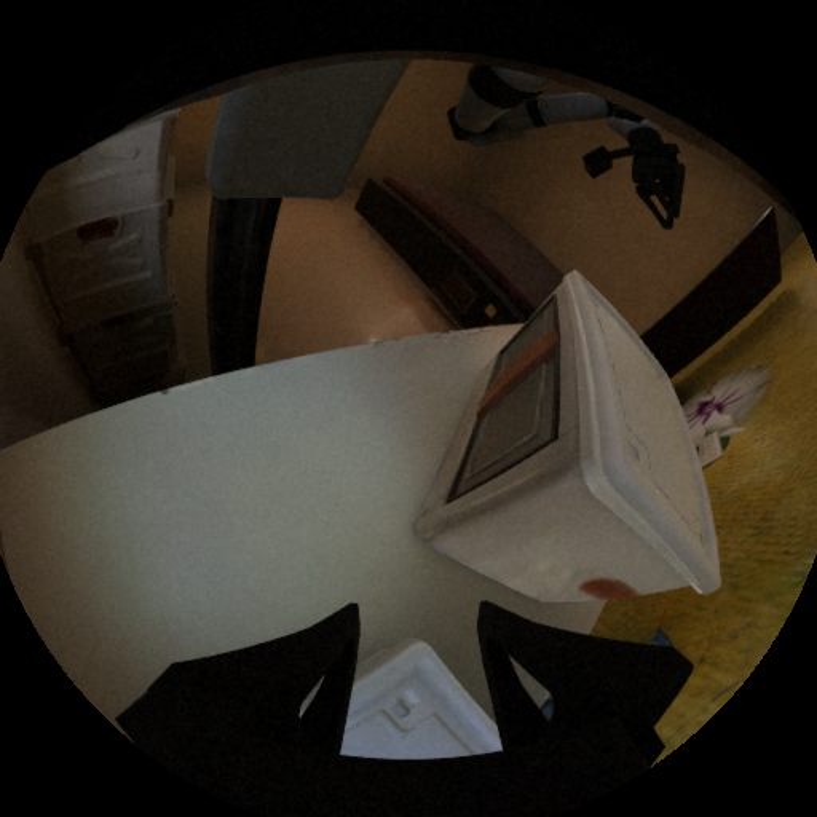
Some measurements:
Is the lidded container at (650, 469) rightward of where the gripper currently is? Yes
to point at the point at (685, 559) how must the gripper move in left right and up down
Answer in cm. 23.9 right, 5.4 down
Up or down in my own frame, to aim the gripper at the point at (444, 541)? down
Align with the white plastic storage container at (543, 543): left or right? right
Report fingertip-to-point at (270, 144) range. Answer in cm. 36.8
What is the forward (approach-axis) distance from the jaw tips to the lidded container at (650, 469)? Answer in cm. 10.1
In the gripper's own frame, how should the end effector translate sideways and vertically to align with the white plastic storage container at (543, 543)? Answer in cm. 12.3 right, 4.7 down
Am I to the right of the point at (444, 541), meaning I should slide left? No
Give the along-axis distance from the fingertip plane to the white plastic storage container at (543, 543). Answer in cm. 15.3
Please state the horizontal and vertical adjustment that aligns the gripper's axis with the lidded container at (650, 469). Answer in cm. 20.2 right, 2.7 up
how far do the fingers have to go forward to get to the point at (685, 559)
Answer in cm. 6.7
